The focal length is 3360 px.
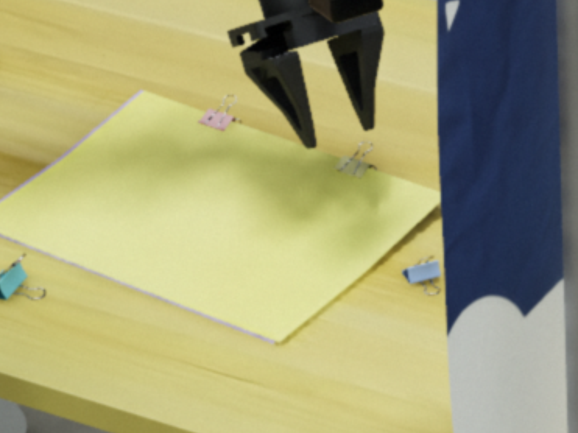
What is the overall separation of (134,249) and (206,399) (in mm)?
198

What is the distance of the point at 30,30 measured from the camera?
281.9cm

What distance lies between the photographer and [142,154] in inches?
103.51

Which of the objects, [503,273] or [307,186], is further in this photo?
[307,186]

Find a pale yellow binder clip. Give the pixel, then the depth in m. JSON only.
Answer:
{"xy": [349, 164], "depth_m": 2.582}

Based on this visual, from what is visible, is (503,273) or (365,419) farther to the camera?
(365,419)

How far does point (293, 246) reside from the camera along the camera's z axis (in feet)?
8.243

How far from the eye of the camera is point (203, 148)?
262.6cm

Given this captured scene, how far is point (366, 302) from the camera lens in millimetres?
2452

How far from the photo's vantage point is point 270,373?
2.387 meters

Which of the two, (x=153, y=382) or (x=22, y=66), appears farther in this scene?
(x=22, y=66)

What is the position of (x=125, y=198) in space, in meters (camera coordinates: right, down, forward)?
(-0.125, -0.014, 2.584)

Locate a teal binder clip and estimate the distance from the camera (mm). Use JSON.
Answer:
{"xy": [8, 276], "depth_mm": 2487}

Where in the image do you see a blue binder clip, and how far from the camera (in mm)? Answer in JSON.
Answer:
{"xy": [427, 267], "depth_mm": 2466}

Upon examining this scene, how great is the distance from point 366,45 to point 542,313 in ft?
1.322

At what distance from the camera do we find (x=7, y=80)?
108.37 inches

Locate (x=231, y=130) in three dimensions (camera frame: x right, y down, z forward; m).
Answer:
(-0.045, -0.068, 2.642)

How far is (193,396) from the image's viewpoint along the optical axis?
7.773 feet

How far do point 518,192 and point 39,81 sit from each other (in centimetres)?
77.4

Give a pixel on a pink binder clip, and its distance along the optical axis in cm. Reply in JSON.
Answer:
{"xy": [214, 120], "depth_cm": 265.1}

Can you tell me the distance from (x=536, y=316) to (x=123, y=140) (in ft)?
1.973

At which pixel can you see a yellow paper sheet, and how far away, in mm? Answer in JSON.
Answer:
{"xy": [232, 226], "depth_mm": 2541}
